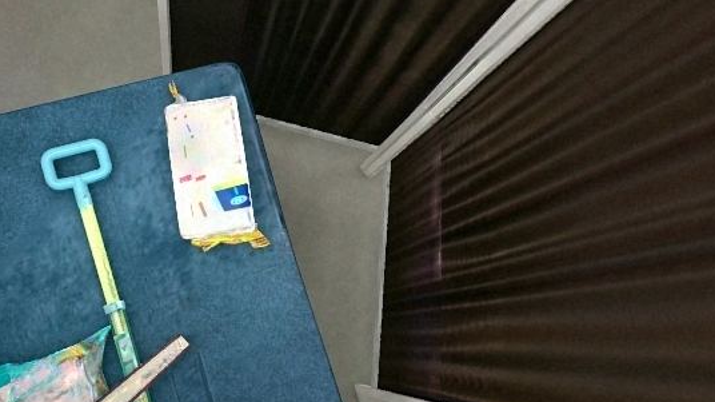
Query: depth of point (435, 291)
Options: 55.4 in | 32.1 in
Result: 55.4 in
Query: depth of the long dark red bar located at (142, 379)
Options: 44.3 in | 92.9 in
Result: 44.3 in
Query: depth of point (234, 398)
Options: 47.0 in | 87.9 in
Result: 47.0 in
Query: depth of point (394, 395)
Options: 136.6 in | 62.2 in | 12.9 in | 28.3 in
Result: 62.2 in
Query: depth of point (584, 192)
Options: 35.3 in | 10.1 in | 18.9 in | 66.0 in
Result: 35.3 in
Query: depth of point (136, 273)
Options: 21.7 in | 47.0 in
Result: 47.0 in
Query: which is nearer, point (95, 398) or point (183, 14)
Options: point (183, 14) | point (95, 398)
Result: point (95, 398)
